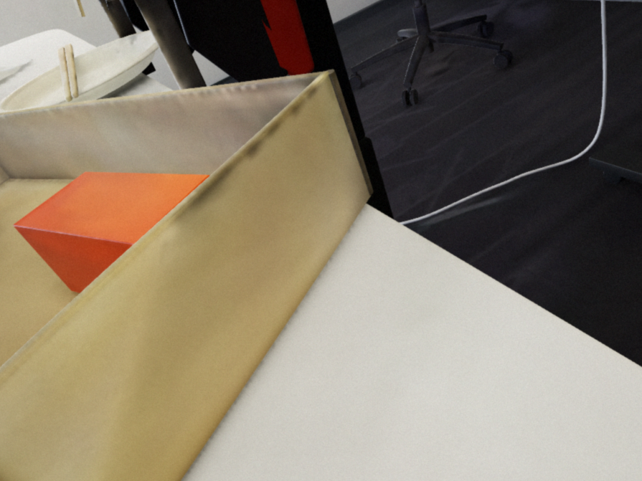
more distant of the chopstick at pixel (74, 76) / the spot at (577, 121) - the spot at (577, 121)
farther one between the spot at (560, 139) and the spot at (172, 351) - the spot at (560, 139)
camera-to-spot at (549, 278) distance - 106.2 cm
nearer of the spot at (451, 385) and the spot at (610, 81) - the spot at (451, 385)
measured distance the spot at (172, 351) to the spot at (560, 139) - 155.6 cm
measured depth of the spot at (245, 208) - 11.2 cm
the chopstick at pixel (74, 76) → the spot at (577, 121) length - 148.4 cm
